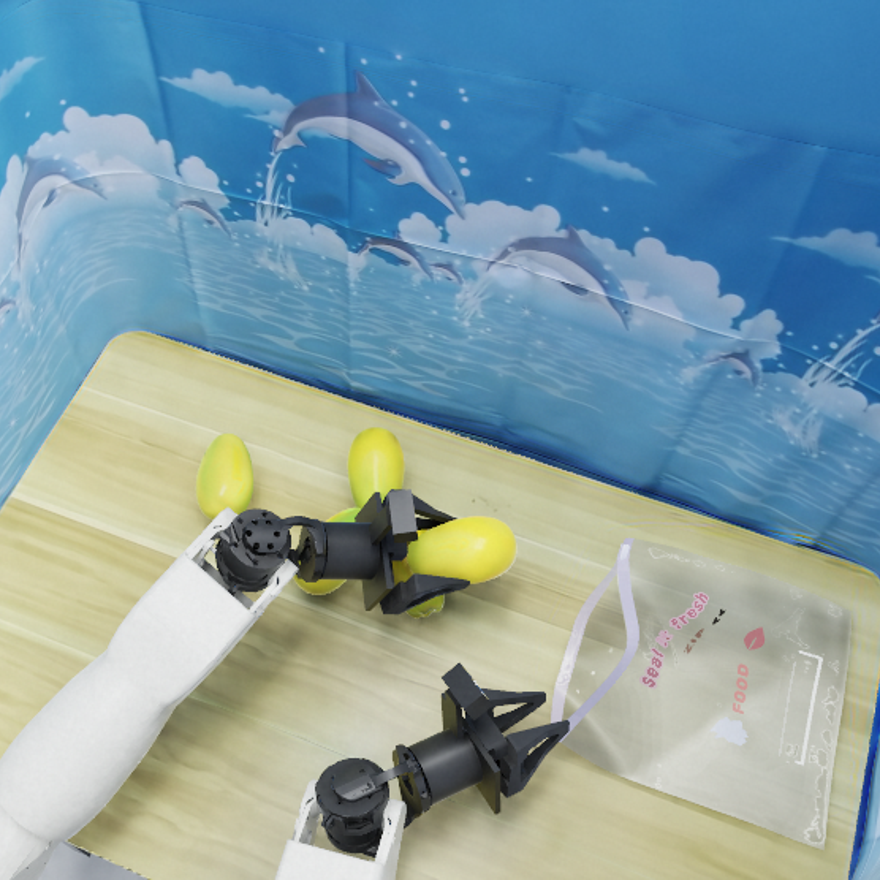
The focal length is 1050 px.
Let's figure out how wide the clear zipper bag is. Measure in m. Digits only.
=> 0.294
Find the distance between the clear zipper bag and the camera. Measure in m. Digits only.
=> 1.119
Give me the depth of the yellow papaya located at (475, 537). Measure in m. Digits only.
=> 1.045
